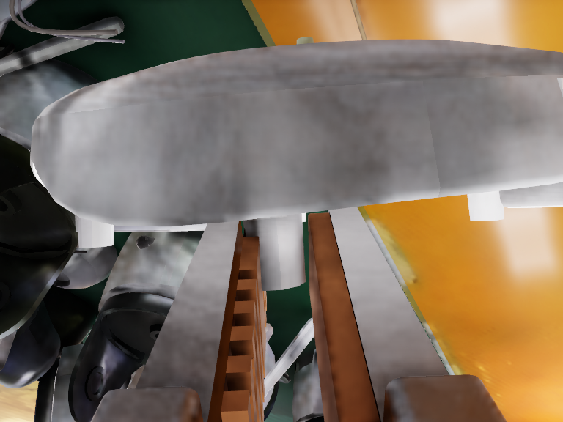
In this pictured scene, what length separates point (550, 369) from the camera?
0.436 metres

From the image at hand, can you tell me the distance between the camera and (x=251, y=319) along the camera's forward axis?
47mm

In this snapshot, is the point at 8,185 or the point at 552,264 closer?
the point at 8,185

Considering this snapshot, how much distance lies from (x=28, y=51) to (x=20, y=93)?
2.4cm

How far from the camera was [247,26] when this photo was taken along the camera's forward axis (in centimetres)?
25.8

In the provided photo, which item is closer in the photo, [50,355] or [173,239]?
[173,239]

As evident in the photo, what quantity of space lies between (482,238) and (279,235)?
0.301m

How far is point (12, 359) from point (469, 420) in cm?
45.1

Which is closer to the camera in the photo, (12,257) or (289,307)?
(12,257)

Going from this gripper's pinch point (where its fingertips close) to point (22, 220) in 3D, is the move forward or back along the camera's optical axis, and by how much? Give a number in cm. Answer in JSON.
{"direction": "forward", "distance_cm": 22.3}

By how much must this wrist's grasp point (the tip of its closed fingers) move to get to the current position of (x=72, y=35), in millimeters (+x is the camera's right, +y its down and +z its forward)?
(-79, -72, 107)

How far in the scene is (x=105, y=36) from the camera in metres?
0.259

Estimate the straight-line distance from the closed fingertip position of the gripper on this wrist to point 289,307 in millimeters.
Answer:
387

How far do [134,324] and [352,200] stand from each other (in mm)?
354

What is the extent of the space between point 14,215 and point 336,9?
0.734 ft

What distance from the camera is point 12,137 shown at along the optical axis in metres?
0.253

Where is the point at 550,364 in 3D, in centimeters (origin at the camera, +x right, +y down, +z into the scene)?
(24.1, 13.7, 43.0)

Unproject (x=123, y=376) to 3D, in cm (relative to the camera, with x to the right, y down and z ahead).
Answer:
(-12.6, 13.2, 38.2)

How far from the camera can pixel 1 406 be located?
0.764m

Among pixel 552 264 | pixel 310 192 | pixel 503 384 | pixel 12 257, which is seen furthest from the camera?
pixel 503 384

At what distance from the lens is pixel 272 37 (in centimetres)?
24.7

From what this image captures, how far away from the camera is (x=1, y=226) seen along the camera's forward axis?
303mm

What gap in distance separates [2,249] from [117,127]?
0.978 ft

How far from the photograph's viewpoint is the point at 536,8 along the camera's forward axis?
0.714 feet

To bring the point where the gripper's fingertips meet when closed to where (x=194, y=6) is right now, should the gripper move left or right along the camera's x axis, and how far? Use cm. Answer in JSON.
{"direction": "left", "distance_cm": 4.7}

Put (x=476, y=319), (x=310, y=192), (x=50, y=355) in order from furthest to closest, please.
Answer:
(x=50, y=355) > (x=476, y=319) > (x=310, y=192)

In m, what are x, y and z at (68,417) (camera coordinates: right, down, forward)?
(-0.186, 0.181, 0.421)
